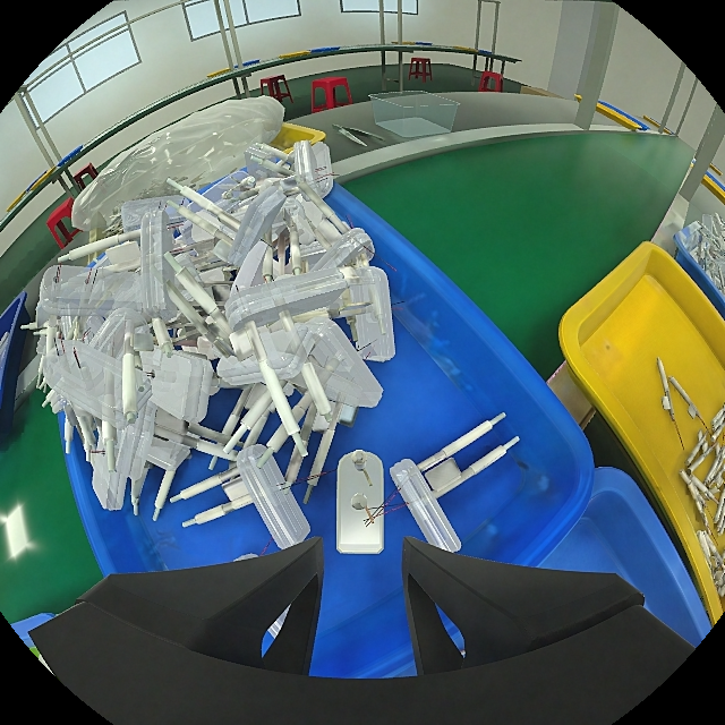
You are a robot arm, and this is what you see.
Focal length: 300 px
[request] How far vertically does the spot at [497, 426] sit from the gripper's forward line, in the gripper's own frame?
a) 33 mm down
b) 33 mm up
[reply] b)
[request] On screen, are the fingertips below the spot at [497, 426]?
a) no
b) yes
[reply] b)
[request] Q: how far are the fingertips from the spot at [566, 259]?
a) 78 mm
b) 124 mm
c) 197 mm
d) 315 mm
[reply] d)
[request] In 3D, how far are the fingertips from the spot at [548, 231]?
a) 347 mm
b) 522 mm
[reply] a)
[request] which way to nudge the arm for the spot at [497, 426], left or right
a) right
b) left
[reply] a)
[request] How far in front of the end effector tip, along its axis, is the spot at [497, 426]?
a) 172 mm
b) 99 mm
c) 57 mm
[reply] c)
